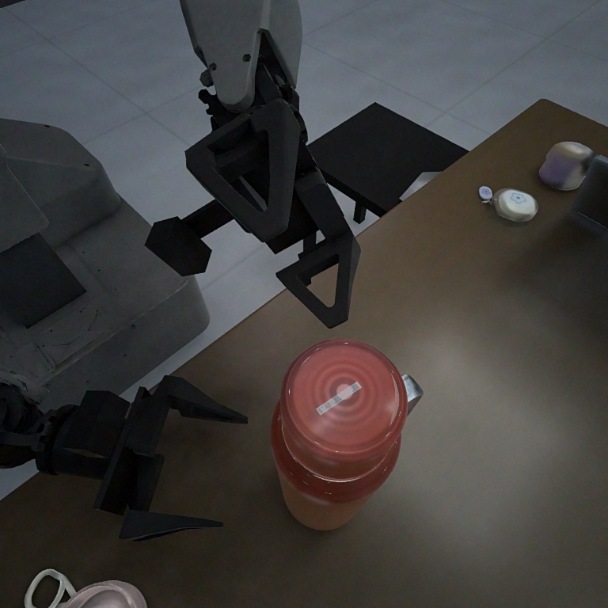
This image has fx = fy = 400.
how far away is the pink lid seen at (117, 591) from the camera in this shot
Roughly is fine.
Approx. 35 cm
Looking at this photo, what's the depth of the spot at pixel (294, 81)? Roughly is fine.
Approx. 40 cm
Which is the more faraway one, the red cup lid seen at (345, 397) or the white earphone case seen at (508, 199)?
The white earphone case
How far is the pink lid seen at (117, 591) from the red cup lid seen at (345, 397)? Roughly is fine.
Approx. 32 cm
